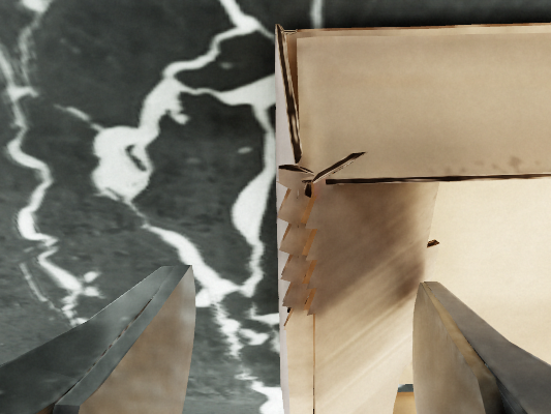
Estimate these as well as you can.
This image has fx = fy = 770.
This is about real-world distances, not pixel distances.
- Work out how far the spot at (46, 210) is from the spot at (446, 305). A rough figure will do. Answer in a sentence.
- distance from the spot at (46, 210) to the spot at (446, 305) is roughly 9 cm
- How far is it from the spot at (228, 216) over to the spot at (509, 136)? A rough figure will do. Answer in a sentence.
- The spot at (228, 216) and the spot at (509, 136) are 7 cm apart.
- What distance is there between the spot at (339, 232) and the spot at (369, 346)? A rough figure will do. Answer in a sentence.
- A straight line from the spot at (339, 232) to the spot at (369, 346) would be 5 cm long.
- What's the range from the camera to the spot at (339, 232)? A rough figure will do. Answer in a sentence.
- The spot at (339, 232) lies at roughly 12 cm from the camera.
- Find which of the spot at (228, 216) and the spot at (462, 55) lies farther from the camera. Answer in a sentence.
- Measured from the camera, the farther of the spot at (228, 216) and the spot at (462, 55) is the spot at (228, 216).
